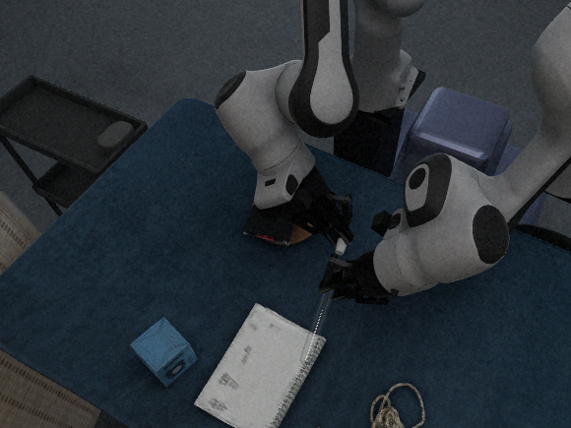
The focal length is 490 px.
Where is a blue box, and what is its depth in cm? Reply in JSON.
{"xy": [156, 353], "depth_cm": 82.2}
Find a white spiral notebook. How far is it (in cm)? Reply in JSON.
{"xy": [269, 349], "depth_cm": 90.7}
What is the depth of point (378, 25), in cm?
106.8
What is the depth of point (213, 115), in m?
1.249
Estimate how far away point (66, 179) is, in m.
1.625
